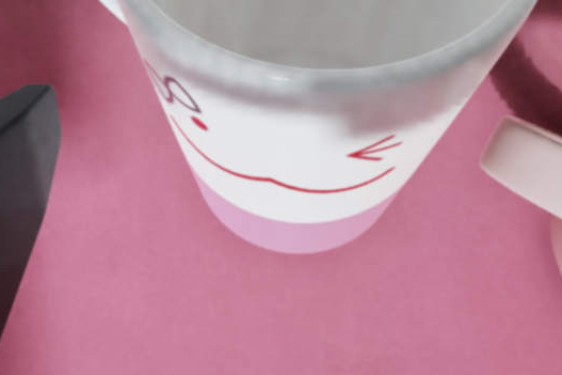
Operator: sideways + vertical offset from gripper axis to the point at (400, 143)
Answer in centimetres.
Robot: right 1.7 cm / down 1.2 cm
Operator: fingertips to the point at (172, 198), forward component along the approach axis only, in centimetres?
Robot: 9.9 cm
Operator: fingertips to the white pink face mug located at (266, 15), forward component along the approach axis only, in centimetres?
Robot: 9.0 cm
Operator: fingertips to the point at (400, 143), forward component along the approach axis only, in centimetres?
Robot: 1.0 cm
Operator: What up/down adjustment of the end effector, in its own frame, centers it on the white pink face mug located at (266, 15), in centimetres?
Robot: down 2.0 cm
